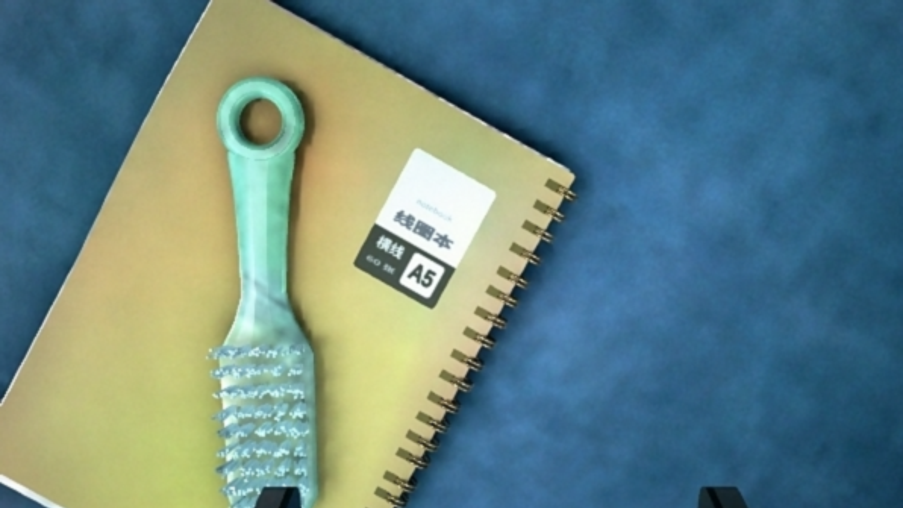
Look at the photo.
How close are the fingertips to the green long handled brush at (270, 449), distance-wise in m?

0.139

Looking down the gripper's axis, how far ahead of the tips is point (721, 363) in m?

0.132

Please report the left/right offset of point (721, 363) from the gripper. Answer in m.

0.090 to the right

